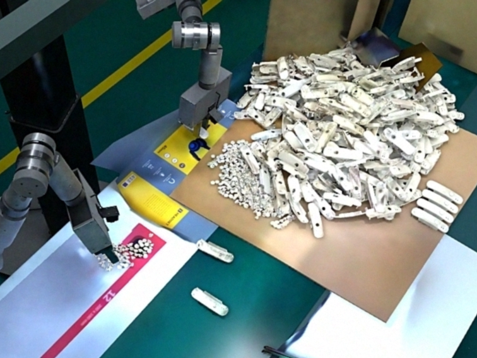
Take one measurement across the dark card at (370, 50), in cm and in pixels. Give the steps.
Real size ≈ 10.2 cm
Endpoints: (359, 58), (389, 38)
Size in pixels = √((389 - 359)² + (58 - 38)²) = 36 px
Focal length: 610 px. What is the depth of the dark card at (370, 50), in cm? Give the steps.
Distance = focal length · real size / size in pixels = 610 · 10.2 / 36 = 172.8 cm
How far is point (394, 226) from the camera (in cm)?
144.6
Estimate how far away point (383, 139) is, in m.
1.516
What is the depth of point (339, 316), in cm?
132.3
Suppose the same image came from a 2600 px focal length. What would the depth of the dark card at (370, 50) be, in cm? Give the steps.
Distance = focal length · real size / size in pixels = 2600 · 10.2 / 36 = 736.7 cm
